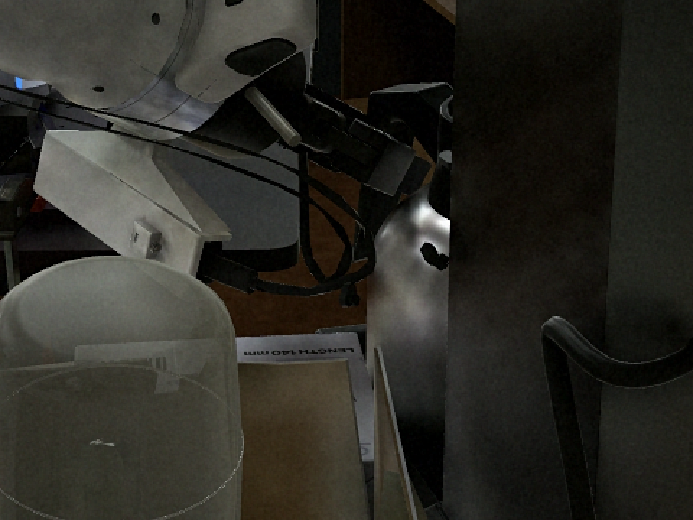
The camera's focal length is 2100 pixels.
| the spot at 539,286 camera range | 80.7 cm. |
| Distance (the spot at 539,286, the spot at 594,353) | 7.9 cm. |
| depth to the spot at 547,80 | 77.7 cm. |
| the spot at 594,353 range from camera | 73.3 cm. |
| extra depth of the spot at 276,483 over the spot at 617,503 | 17.9 cm. |
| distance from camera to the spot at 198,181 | 161.1 cm. |
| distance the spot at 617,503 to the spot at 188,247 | 29.6 cm. |
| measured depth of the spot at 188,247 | 99.4 cm. |
